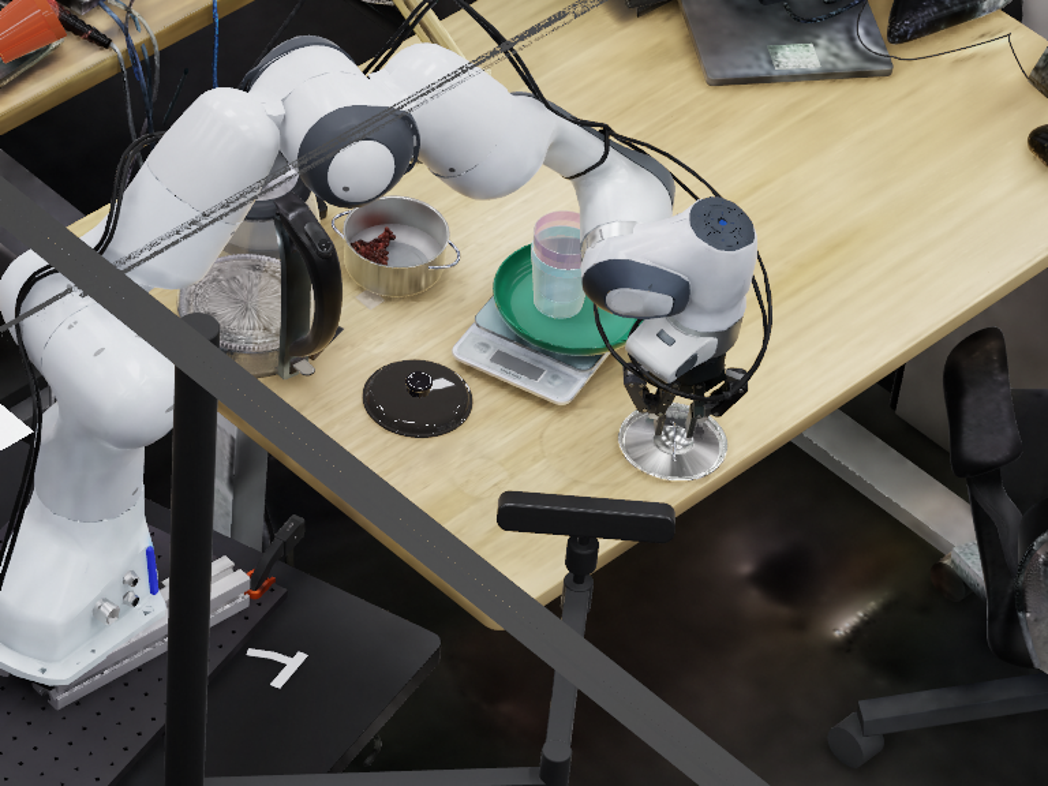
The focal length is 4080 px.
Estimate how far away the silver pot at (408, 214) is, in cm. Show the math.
Actual span ~ 12.5 cm
Edge pixels: (345, 266), (448, 226)
Apparent span = sqrt((448 - 345)**2 + (266 - 226)**2) = 110 px
Depth = focal length * actual span / apparent span = 4080 * 12.5 / 110 = 463.6 cm
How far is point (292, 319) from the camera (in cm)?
442.1
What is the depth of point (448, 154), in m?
3.99
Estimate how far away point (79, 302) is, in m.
3.99
